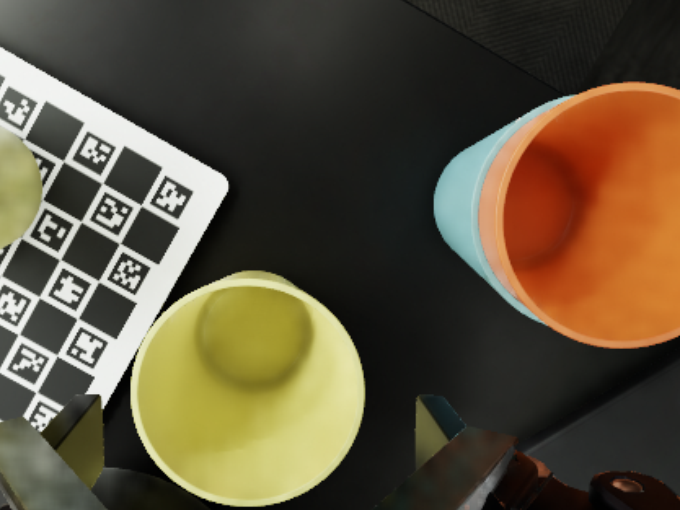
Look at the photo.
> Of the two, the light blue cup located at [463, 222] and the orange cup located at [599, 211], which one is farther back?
The orange cup.
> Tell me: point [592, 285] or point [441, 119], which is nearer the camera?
Point [592, 285].
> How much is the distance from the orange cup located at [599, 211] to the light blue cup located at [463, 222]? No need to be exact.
3 inches.
